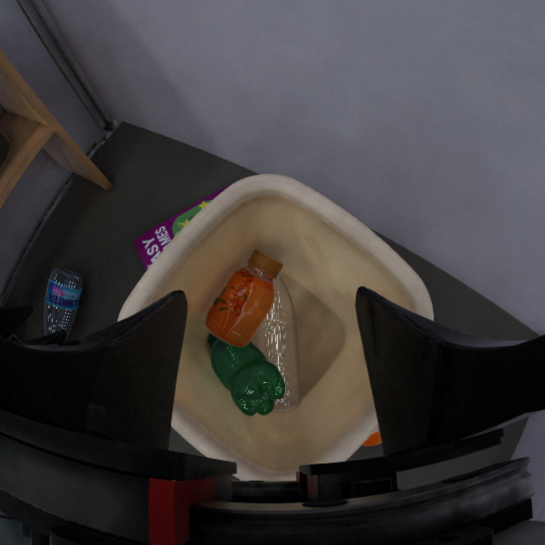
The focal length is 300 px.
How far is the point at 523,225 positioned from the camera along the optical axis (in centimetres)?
28.2

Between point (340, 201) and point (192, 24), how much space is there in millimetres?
357

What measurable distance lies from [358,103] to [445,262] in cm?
32.2

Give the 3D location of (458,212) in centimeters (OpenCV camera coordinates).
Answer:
(24.9, -8.1, 34.5)

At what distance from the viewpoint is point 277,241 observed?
360 millimetres

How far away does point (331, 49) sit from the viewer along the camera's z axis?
236mm

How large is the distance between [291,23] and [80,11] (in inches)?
14.80

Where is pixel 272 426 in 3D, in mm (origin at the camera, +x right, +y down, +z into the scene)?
(-1, 186, 330)

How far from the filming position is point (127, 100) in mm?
502

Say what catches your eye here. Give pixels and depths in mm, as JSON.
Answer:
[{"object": "clear plastic bottle", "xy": [60, 304], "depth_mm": 419}, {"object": "orange plastic bottle", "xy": [248, 311], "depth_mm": 348}]

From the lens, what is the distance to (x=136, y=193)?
53.8 cm

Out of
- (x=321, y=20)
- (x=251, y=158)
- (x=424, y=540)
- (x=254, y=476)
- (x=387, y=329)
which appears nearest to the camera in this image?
(x=424, y=540)

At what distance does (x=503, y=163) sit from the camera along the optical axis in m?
0.234

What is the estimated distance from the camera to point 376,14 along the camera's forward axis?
0.178 m

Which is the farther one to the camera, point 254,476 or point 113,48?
point 113,48

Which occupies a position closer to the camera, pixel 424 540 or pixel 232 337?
pixel 424 540

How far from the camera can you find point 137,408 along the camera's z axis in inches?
3.46

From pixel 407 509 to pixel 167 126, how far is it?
0.649 m
